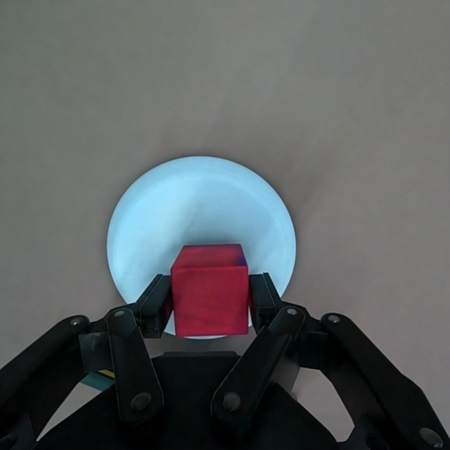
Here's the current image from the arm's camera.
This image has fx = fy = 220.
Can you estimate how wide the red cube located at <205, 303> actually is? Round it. Approximately 5 centimetres
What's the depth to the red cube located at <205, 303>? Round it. Approximately 14 centimetres
